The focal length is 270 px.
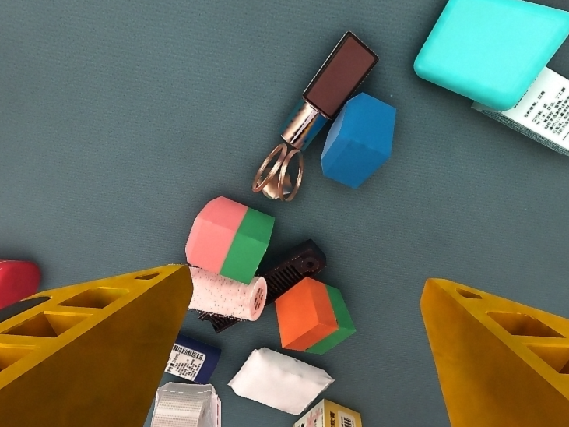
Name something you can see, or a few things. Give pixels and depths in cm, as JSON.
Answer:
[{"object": "white bandage roll", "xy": [173, 420], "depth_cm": 24.2}, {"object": "turquoise rounded block", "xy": [486, 53], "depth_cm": 10.3}, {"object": "blue small block", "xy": [365, 153], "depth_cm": 11.4}, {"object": "white packet", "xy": [270, 384], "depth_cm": 23.3}]

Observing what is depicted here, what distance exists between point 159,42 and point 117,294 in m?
0.129

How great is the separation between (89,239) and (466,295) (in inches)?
9.05

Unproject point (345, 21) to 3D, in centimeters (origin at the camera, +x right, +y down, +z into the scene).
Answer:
(3.2, -9.9, 12.5)

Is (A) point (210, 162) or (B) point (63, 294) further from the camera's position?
(A) point (210, 162)

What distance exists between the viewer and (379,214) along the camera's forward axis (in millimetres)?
177

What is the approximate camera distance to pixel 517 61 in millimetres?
98

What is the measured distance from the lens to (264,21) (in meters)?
0.130

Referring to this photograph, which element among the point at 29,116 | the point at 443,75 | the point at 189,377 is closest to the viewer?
the point at 443,75

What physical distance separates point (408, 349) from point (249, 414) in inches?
6.82

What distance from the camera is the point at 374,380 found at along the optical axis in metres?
0.253

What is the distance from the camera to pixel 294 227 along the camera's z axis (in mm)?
188

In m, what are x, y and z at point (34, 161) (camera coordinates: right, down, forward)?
(-0.154, -0.034, 0.178)

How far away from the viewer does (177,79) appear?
0.147 metres

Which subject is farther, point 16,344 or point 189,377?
point 189,377

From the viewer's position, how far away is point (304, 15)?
126 mm

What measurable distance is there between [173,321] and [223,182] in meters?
0.101

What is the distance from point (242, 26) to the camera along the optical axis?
132 millimetres
